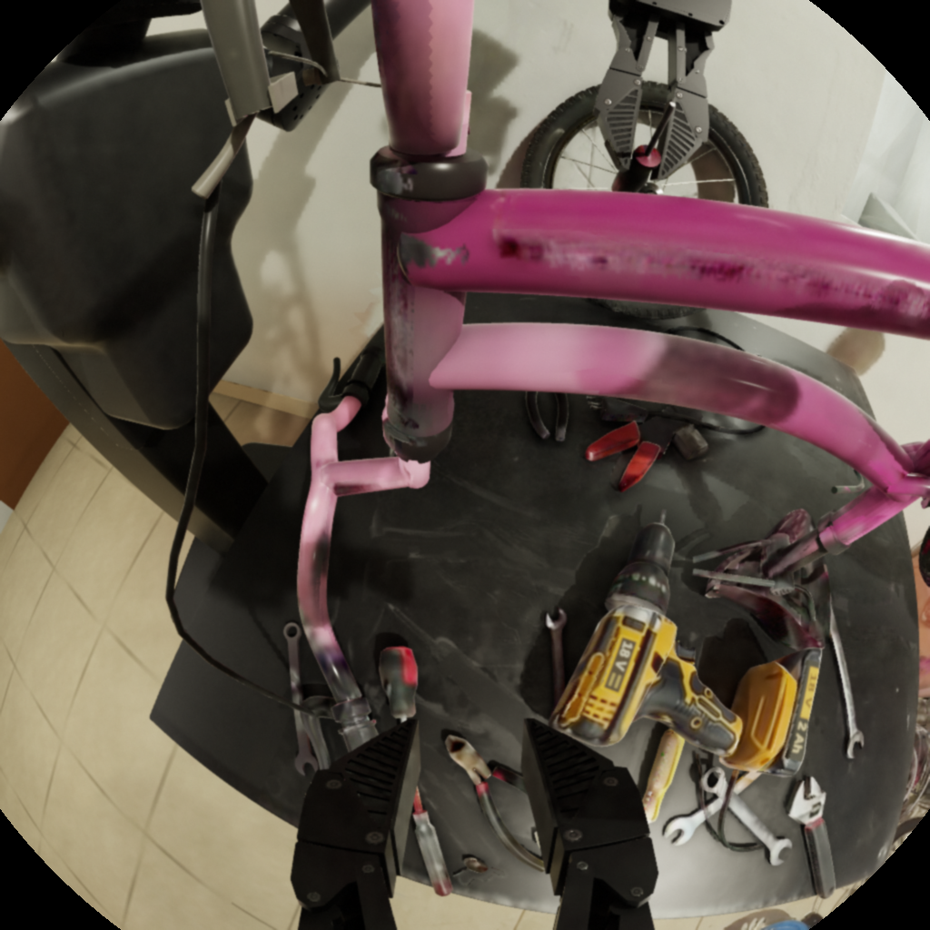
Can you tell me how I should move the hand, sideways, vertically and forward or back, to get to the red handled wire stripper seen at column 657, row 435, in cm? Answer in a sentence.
In gripper coordinates, the offset from the fingertips to the red handled wire stripper seen at column 657, row 435 is 22.0 centimeters to the right, 17.8 centimeters up and 26.7 centimeters forward.

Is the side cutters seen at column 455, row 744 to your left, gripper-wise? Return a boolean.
true

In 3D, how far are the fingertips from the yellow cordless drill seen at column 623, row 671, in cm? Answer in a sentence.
The gap between the jaw tips and the yellow cordless drill seen at column 623, row 671 is about 16.1 centimeters.

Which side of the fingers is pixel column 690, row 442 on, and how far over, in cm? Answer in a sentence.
Taken left-right from the claw, pixel column 690, row 442 is located 26.1 centimeters to the right.

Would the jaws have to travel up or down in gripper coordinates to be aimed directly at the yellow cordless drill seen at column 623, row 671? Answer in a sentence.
In the tool frame, pointing straight at the yellow cordless drill seen at column 623, row 671 requires the gripper to move down.

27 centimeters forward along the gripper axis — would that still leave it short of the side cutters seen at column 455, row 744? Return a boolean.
false

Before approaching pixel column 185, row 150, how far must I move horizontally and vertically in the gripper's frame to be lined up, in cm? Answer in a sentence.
The sideways and vertical offset from the gripper's axis to pixel column 185, row 150 is 21.6 centimeters to the left and 36.0 centimeters up.

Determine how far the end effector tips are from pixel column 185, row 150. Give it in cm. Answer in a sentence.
The straight-line distance between the gripper tips and pixel column 185, row 150 is 42.0 centimeters.

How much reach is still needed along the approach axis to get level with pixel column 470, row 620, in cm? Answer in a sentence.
The forward distance from the fingertips along the approach axis to pixel column 470, row 620 is 19.6 centimeters.

